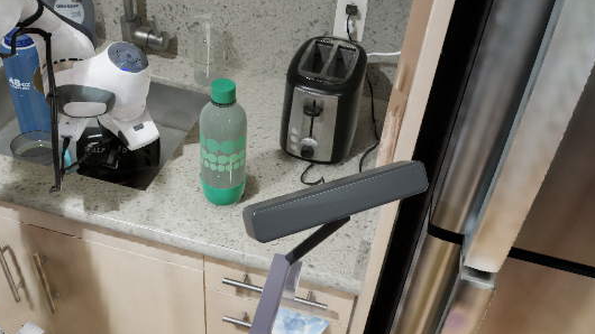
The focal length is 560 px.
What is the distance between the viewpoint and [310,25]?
4.474 feet

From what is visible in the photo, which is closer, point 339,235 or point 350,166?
point 339,235

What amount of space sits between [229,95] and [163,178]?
28.3cm

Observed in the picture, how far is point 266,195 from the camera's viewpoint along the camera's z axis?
112.7 cm

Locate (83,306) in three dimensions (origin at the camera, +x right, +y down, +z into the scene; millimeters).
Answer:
(-496, 324, 1312)

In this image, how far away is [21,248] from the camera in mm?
1231

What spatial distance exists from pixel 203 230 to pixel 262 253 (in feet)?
0.396

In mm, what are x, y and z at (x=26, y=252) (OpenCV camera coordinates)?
(-591, 187, 1238)

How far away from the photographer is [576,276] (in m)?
0.633

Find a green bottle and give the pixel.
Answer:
(222, 156)

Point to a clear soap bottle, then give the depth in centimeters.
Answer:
[210,50], 134.9 centimeters

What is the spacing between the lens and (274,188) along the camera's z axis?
1.145 meters

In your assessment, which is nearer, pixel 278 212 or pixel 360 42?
pixel 278 212

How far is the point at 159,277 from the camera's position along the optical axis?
116.0cm

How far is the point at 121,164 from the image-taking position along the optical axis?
1322 millimetres

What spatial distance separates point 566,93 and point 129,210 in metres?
0.823

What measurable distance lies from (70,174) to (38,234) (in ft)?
0.534

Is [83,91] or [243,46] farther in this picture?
[243,46]

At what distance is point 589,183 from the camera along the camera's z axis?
556 mm
